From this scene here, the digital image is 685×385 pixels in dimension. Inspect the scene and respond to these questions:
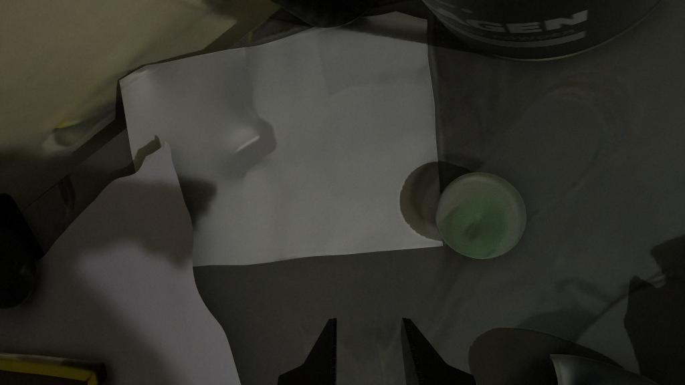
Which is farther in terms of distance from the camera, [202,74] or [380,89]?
[202,74]

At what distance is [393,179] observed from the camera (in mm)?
304

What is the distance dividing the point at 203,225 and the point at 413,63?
168 millimetres

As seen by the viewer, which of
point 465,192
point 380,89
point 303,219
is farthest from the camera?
point 303,219

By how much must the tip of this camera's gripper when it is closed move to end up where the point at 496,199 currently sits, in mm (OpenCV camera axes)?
(65, -35, 97)

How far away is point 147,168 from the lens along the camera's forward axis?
0.346 m

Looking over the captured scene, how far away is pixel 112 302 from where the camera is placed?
0.378 metres

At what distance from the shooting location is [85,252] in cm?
39.0

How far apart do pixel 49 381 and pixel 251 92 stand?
0.266 metres

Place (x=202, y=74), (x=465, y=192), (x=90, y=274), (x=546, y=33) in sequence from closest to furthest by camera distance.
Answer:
(x=546, y=33) → (x=465, y=192) → (x=202, y=74) → (x=90, y=274)

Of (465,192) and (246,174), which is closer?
(465,192)

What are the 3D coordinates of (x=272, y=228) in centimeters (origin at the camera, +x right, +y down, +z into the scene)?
(-4.3, 2.2, 33.6)

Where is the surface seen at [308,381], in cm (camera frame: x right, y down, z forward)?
(-0.8, 4.3, 12.4)

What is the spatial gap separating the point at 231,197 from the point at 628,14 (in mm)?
236

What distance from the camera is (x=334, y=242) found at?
0.319m

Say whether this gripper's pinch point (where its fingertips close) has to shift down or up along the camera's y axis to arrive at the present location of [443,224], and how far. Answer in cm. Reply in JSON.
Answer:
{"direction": "up", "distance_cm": 2.3}

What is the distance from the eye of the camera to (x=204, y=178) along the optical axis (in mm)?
355

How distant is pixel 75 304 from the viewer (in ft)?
1.313

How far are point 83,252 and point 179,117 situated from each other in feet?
0.406

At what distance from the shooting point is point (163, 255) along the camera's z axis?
0.344 metres

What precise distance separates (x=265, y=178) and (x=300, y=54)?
7.7 cm

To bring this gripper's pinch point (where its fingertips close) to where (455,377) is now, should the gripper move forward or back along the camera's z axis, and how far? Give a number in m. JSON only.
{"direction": "back", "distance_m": 0.037}

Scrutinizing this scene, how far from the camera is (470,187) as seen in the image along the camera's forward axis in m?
0.264

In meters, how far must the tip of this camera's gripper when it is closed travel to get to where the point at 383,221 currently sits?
0.147

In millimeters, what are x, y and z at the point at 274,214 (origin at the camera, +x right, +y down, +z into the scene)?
(-41, 14, 335)

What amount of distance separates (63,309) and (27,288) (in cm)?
3.2

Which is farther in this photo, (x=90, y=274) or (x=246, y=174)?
(x=90, y=274)
